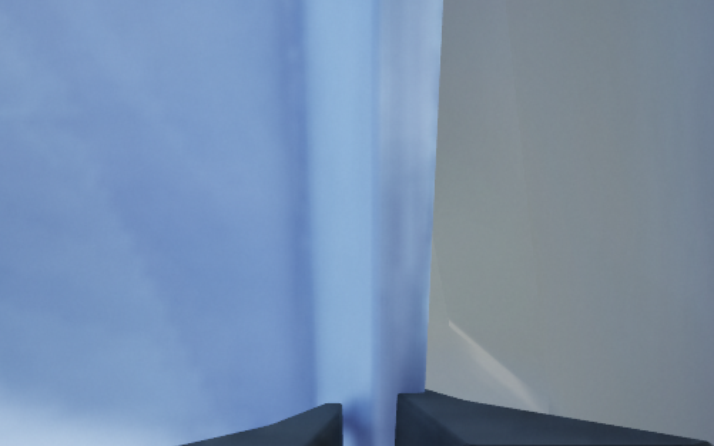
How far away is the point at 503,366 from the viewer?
0.30 m

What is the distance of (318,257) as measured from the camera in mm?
140

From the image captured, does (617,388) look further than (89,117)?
Yes

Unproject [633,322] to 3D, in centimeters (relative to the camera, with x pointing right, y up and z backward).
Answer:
(6.1, -2.2, -21.0)

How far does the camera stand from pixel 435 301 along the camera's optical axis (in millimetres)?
296

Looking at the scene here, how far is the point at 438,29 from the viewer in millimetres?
93

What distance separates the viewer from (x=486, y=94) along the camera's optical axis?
0.24 meters

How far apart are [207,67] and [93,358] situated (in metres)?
0.06

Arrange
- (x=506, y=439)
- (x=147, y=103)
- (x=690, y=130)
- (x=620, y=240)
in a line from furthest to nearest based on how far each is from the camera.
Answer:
(x=620, y=240)
(x=690, y=130)
(x=147, y=103)
(x=506, y=439)

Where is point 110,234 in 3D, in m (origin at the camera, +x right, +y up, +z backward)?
(-0.038, -0.002, -0.147)

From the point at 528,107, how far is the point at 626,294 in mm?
52

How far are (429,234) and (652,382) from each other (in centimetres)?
12.3

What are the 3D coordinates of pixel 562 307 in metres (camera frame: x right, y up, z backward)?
(0.055, -0.023, -0.257)

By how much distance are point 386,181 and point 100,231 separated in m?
0.06

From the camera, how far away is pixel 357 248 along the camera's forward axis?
0.12m

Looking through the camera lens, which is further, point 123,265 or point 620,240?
point 620,240

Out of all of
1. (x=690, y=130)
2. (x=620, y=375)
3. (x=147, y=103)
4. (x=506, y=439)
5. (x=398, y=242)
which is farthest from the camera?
(x=620, y=375)

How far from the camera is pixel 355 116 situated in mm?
106

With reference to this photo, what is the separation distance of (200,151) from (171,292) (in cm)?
2.7

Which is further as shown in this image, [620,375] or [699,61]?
[620,375]

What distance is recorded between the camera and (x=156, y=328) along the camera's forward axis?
15.7 centimetres

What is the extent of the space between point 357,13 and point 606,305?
14.4 cm

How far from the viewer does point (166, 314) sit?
6.10 inches
